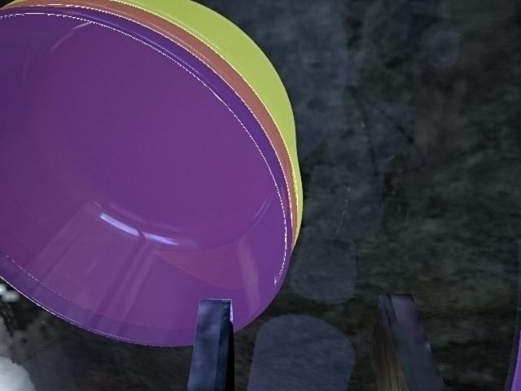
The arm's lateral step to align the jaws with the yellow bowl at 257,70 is 12 mm left.
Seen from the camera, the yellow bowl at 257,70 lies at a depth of 150 mm.
